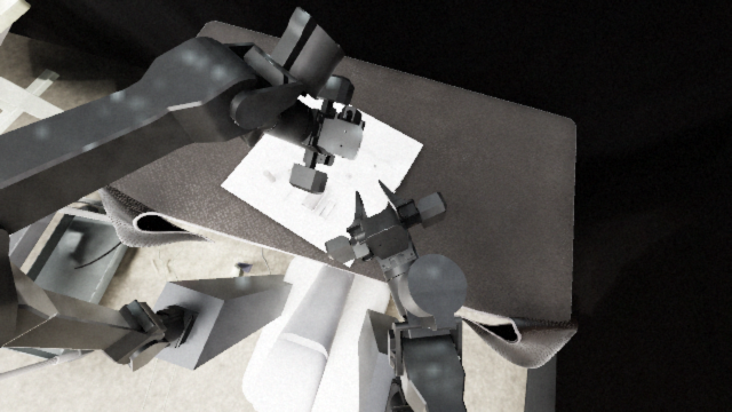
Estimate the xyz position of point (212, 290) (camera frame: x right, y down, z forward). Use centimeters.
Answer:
(-37.8, 20.6, 54.4)

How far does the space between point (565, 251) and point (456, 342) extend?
1.639 ft

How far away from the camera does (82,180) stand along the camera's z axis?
15.3 centimetres

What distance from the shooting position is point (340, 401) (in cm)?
91.7

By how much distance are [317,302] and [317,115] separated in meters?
0.50

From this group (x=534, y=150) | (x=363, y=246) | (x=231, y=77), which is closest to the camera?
(x=231, y=77)

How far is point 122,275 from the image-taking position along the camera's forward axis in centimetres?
122.3

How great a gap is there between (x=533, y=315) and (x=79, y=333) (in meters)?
0.76

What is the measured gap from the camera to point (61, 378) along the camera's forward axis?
108.6 centimetres

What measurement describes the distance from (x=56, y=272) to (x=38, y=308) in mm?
1617

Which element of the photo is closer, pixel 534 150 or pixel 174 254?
pixel 534 150

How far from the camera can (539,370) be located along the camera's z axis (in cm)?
116.2

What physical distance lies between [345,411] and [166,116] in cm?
117.5

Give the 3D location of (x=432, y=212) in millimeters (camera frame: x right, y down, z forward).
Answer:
(93, 9, 308)

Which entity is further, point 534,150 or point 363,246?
point 534,150

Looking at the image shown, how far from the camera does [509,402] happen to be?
1.14 meters

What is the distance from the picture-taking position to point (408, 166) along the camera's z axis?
596mm

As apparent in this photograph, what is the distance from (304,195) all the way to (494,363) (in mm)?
1354

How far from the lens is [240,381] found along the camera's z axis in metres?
1.11

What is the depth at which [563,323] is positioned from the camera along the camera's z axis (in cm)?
50.8

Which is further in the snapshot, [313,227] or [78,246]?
[78,246]

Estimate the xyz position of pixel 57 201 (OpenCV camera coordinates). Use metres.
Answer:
(-0.210, -0.003, 0.151)

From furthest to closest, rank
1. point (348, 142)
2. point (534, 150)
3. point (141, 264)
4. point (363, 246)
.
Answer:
point (141, 264), point (534, 150), point (348, 142), point (363, 246)
